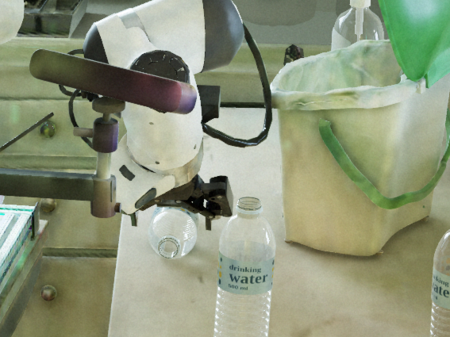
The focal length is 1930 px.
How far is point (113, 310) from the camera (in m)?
2.250
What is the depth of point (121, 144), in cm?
222.0
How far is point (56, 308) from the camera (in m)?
3.473
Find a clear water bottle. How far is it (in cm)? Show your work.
Position in the image: (248, 243)
Endpoints: (216, 283), (272, 286)
Span in pixels = √((272 − 216)² + (286 − 283)²) = 56 px
Physical span ≈ 6.0 cm
Depth = focal length × physical span / span in pixels = 1930 × 6.0 / 56 = 206.8 cm
